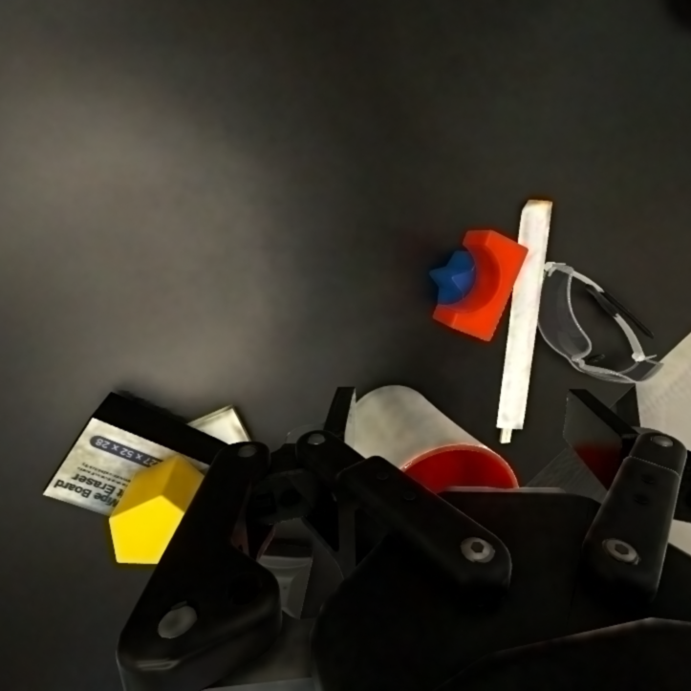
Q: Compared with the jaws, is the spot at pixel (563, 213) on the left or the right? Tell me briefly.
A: For the spot at pixel (563, 213), it's right.
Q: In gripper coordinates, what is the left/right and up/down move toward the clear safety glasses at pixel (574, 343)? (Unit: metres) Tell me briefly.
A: Move the gripper 0.115 m right and 0.019 m down.
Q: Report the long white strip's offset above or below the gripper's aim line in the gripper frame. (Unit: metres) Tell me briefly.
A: Roughly 0.007 m up.
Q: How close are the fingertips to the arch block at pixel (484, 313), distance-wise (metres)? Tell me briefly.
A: My estimate: 0.078 m.
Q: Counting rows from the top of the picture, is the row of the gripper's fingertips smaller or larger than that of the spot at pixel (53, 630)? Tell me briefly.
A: The row number is smaller for the gripper's fingertips.
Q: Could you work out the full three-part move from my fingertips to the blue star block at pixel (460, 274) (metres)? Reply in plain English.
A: 0.018 m right, 0.039 m up and 0.098 m forward from the fingertips.
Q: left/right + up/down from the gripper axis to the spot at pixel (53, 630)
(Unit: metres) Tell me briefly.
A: It's 0.260 m left and 0.199 m down.
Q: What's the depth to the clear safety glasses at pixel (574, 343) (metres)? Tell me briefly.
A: Somewhere near 0.304 m.
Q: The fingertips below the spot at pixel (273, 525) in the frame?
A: No.
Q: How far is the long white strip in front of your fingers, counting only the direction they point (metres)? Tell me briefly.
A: 0.150 m or so.
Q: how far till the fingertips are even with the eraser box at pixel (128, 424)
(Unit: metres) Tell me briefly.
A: Around 0.047 m forward.
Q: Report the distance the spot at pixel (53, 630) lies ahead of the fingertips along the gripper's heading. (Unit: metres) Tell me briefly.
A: The spot at pixel (53, 630): 0.049 m.
